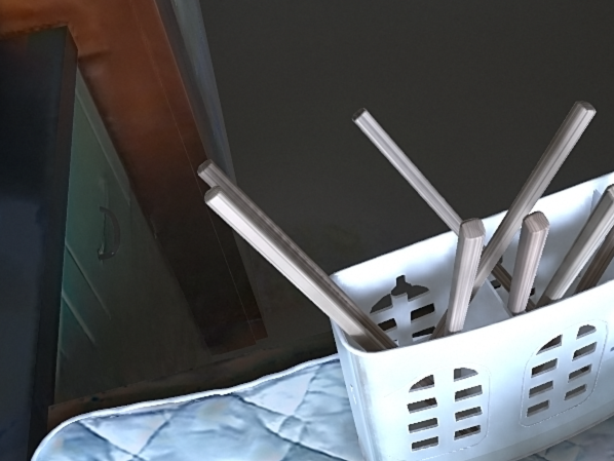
Input: The point at 394,392: less than 500 millimeters from camera?
Output: Yes
Input: Check whether the point at 474,325 lies at a greater depth than the point at 411,373.
Output: Yes
Input: what is distance of the point at 478,310 to the camera
Output: 348 millimeters
